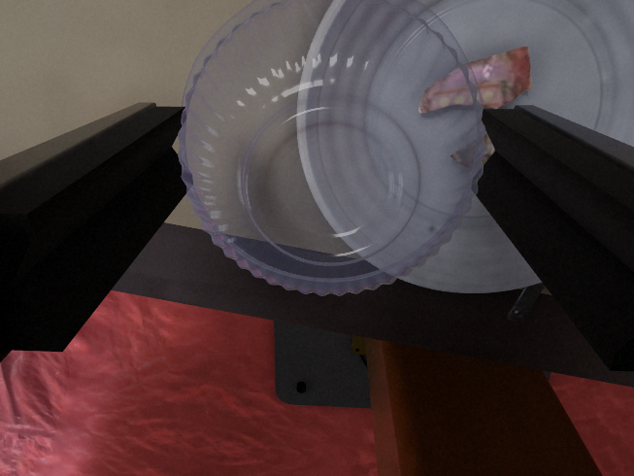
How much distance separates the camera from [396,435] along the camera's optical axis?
0.42m

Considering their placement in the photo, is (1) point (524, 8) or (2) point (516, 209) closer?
(2) point (516, 209)

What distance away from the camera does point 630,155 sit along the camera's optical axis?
7.6 cm

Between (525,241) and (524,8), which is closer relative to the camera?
(525,241)

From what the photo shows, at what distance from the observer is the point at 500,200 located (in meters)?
0.10

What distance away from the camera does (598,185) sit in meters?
0.07

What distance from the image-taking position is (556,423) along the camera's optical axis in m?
0.43

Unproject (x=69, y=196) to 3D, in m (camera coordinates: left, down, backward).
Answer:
(0.034, -0.006, -0.064)

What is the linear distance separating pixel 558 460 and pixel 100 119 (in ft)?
1.40

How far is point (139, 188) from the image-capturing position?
3.82 inches

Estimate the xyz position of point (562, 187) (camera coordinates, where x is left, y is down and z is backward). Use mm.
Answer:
(-38, -8, -77)

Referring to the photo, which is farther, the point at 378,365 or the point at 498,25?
the point at 378,365

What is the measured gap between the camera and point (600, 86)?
0.530 ft

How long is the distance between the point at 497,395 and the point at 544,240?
41.6 cm

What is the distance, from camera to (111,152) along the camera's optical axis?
0.260 ft

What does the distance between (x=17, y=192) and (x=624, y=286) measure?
3.17 inches

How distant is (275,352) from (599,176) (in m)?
0.75
